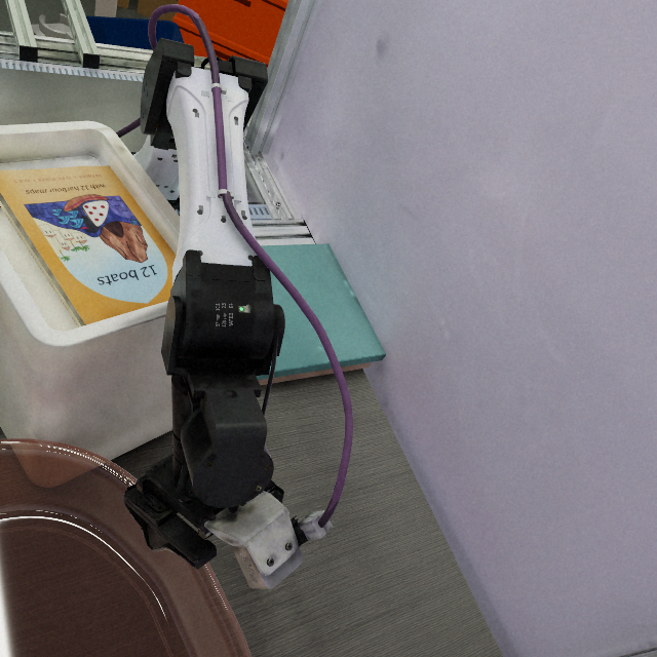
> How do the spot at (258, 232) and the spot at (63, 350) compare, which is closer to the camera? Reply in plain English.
Depth-wise, of the spot at (258, 232) and the spot at (63, 350), the nearer is the spot at (63, 350).
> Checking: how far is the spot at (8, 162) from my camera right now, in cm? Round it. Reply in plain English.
From the viewpoint of this photo, the spot at (8, 162) is 60 centimeters away.
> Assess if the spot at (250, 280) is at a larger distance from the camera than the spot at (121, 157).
Nope
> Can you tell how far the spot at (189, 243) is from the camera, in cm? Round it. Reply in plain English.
The spot at (189, 243) is at a depth of 43 centimeters.
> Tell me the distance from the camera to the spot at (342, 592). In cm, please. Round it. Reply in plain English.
The depth at the spot at (342, 592) is 71 centimeters.
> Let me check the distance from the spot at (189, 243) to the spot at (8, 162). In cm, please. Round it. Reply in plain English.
The Euclidean distance from the spot at (189, 243) to the spot at (8, 162) measures 30 centimeters.
